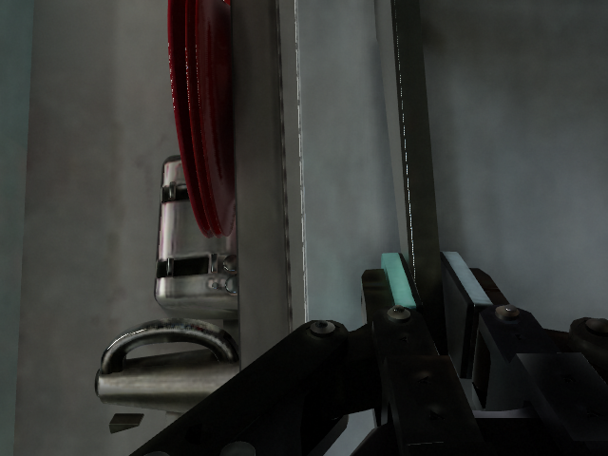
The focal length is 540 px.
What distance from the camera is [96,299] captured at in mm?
1067

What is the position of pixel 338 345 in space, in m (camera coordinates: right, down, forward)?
(0.007, 0.025, 0.116)

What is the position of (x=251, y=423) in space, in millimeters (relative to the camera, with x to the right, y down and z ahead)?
(-9, 34, 94)

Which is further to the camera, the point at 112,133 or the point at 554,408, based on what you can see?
the point at 112,133

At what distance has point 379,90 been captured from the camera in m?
0.195

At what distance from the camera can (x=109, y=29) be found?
116.9 centimetres

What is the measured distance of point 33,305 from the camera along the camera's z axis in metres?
1.063

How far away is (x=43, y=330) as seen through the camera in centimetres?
105.5

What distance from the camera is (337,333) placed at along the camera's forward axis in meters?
0.120

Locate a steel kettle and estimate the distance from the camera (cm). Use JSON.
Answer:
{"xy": [191, 369], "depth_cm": 79.4}

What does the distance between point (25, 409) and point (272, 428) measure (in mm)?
1112

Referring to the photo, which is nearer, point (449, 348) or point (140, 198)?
point (449, 348)

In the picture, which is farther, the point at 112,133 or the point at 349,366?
the point at 112,133

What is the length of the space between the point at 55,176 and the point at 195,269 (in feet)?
1.546

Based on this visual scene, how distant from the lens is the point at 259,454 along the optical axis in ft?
0.322

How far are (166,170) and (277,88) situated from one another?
51.3 cm

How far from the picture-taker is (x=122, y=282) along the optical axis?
42.27 inches

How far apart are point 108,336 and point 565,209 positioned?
3.319 ft
